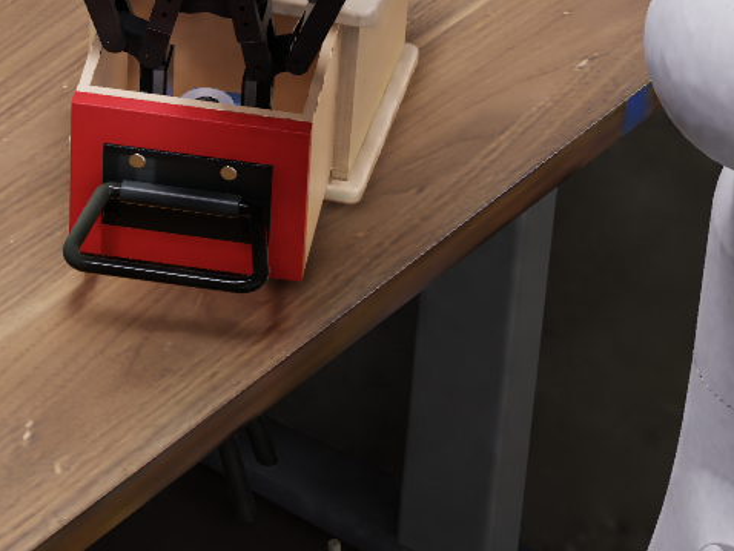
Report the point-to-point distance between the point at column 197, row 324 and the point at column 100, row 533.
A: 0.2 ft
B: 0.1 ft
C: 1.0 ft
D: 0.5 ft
D
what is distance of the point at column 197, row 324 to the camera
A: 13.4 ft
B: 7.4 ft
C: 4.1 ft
B
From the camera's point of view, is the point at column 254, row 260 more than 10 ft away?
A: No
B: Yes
A
